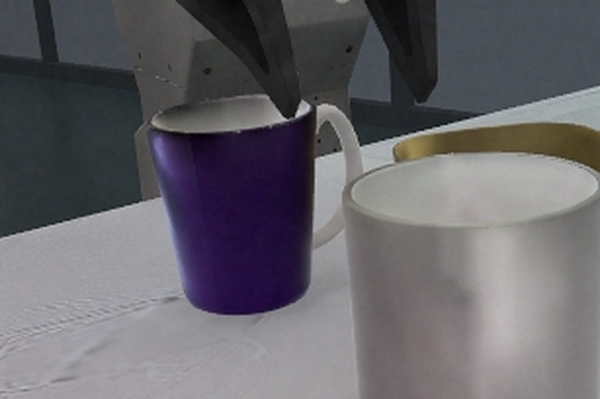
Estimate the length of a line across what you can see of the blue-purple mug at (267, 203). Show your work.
Physical span ≈ 10.6 cm
Edges: (243, 96), (291, 304)
Apparent span = sqrt((291 - 243)^2 + (304 - 96)^2) = 213 px
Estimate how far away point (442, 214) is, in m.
0.408
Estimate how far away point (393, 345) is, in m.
0.353
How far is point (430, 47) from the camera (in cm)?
36.5
